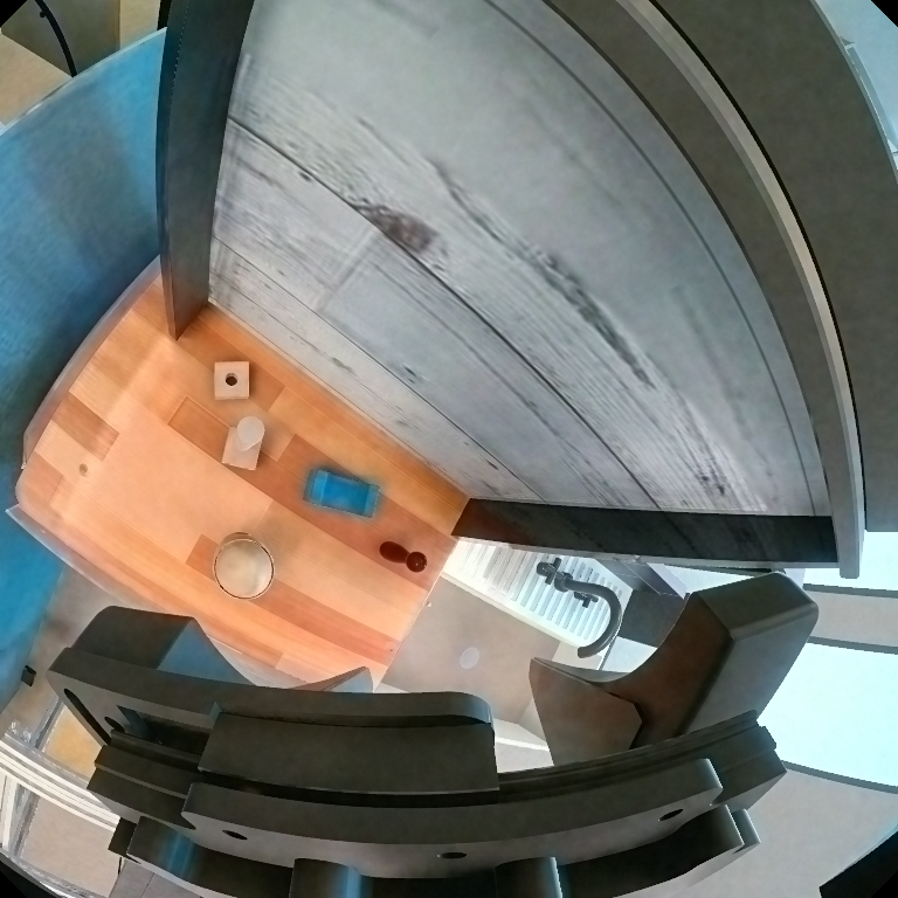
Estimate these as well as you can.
In camera coordinates, the blue block at (x=330, y=484) has a depth of 14.1 inches.
Aligning the TCP with the pale wooden egg requires a shift to the left.
The side of the gripper that the dark red peg is on is the left.
To grasp the blue block at (x=330, y=484), the jaws have to slide left.
In the plane at right angles to the fingers, the tool must move to align with the square block at (x=223, y=367) by 7.1 inches left and 3.3 inches up.
The separation between the fingertips and pixel (x=308, y=280) measures 8.4 inches.
My fingers reach pixel (x=610, y=165) once I move 1.7 inches right, 6.7 inches up and 0.2 inches forward.
Along the tool axis, the pale wooden egg sits beyond the tool tip by 4.5 inches.
